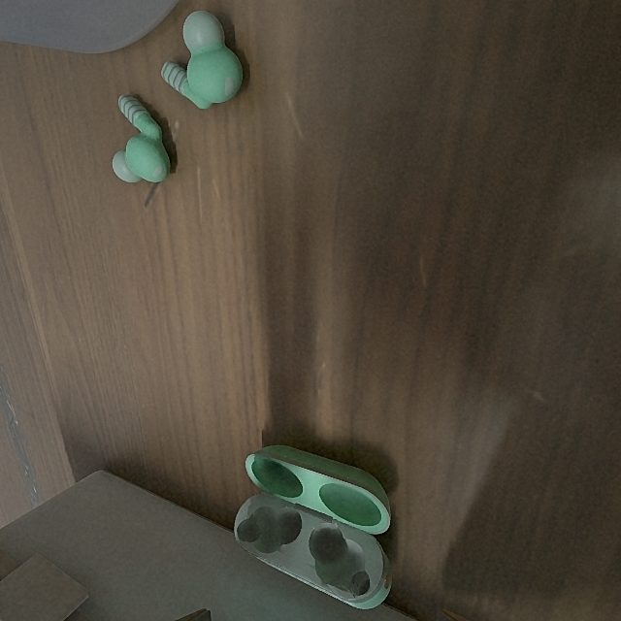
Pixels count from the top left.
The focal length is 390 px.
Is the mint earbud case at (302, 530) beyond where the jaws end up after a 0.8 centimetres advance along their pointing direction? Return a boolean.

true

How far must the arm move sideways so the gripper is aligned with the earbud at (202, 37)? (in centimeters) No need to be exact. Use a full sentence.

The lateral offset of the earbud at (202, 37) from the gripper fingertips is 3 centimetres to the left.

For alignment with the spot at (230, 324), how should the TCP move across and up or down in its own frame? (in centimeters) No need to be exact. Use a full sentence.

In the gripper frame, pointing the fingers straight at the spot at (230, 324) calls for a shift of 4 centimetres to the left and 9 centimetres up.

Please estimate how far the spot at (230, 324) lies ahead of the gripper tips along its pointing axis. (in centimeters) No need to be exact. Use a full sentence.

Counting only the direction the gripper points, the spot at (230, 324) is ahead of the jaw tips by 5 centimetres.

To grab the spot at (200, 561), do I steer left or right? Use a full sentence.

The spot at (200, 561) is positioned to the gripper's left.

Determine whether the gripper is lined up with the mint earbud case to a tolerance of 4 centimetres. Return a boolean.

true

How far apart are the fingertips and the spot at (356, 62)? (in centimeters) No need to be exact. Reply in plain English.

Straight-line range from the fingertips to the spot at (356, 62): 17 centimetres.

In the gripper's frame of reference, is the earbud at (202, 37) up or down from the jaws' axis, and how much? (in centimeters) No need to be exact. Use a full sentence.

In the gripper's frame, the vertical correction needed to align with the earbud at (202, 37) is 18 centimetres up.

